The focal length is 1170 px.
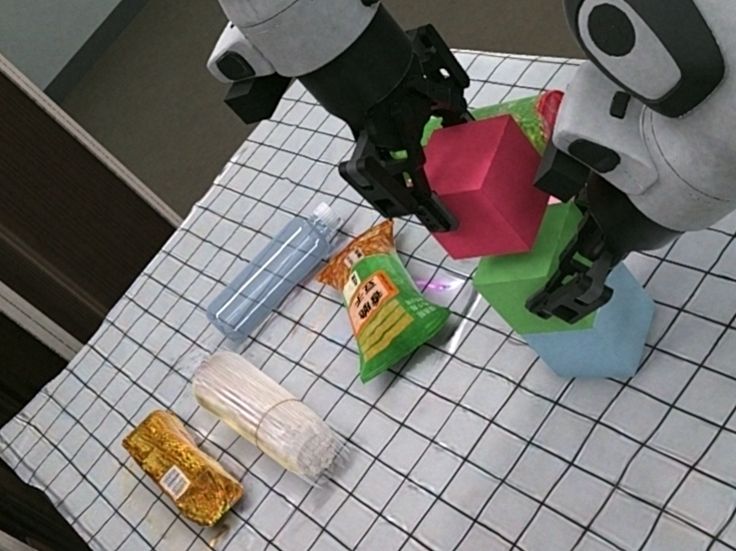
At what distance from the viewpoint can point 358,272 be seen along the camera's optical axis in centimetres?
114.0

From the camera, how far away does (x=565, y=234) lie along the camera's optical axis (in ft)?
2.839

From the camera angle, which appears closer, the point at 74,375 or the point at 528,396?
the point at 528,396

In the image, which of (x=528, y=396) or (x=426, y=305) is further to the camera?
(x=426, y=305)

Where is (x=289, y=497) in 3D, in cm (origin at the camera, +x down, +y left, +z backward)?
(20.6, 7.3, -108.2)

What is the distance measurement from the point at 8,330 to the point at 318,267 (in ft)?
2.291

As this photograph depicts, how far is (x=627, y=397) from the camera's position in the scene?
35.68 inches

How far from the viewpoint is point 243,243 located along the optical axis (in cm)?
141.8

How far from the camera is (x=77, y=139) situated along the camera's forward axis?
2218 mm

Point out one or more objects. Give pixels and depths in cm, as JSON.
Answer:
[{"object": "translucent blue plastic bottle", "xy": [232, 317], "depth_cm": 125.3}, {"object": "light blue cube", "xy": [579, 353], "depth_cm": 91.7}, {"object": "gold snack package", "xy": [174, 454], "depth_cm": 114.9}]

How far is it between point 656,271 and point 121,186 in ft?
4.914

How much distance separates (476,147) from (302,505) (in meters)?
0.409

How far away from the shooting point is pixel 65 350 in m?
1.866

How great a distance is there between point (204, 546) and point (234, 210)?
504 millimetres

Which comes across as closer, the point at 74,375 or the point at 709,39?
the point at 709,39

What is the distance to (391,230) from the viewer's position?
1.205 metres

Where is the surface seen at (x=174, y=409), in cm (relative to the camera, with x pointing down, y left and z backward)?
(14.8, 21.3, -128.9)

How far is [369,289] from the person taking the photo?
3.644 feet
